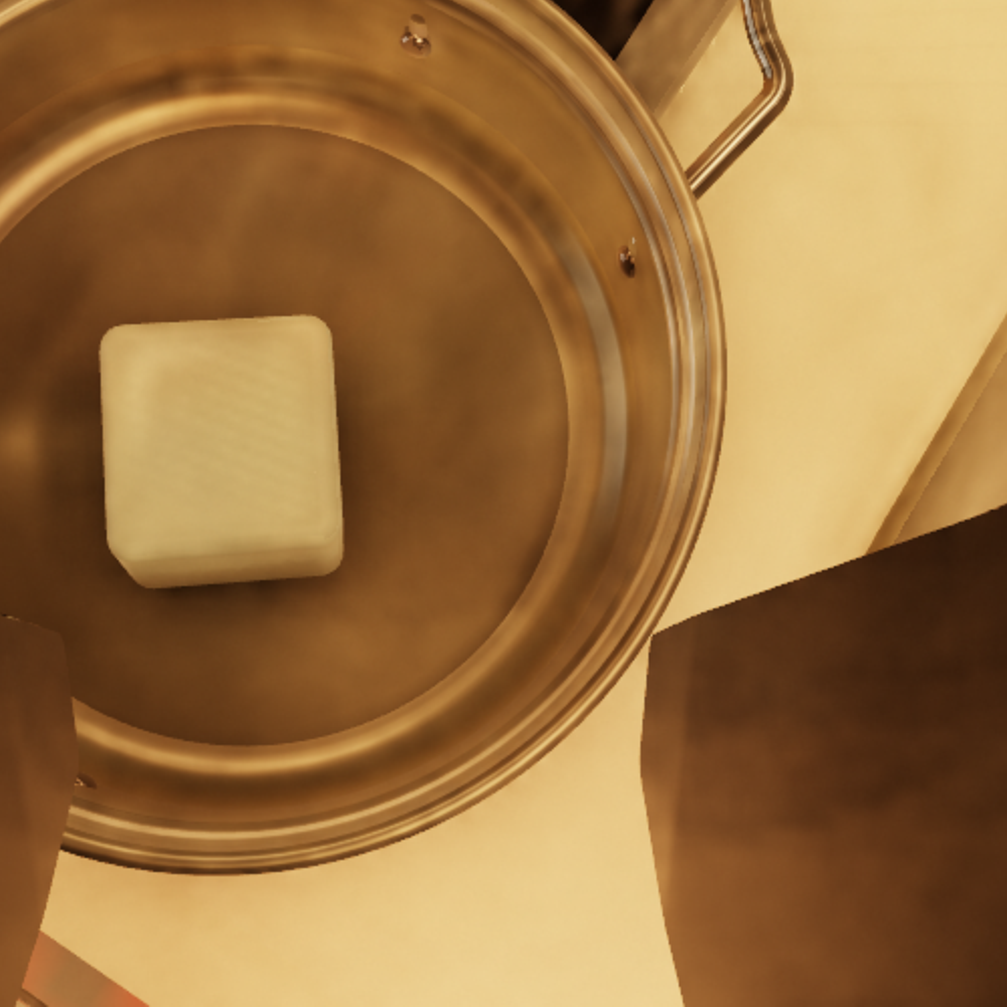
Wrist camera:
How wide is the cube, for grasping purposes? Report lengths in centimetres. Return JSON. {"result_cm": 2.4}
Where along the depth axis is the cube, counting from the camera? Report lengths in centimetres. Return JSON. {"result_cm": 17.6}
